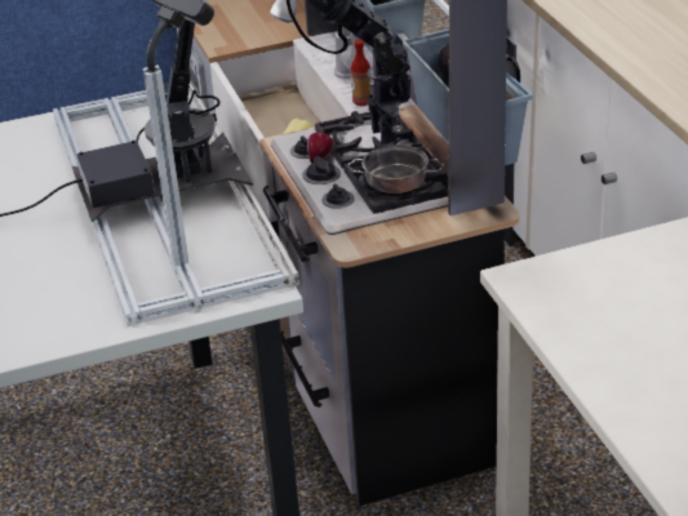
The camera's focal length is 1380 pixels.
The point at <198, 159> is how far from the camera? roughly 2.02 m
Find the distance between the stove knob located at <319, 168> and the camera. roughly 2.11 m
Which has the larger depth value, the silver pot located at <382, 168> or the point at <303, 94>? the point at <303, 94>
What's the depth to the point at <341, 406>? roughly 2.21 m
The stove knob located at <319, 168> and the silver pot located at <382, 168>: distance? roughly 0.10 m
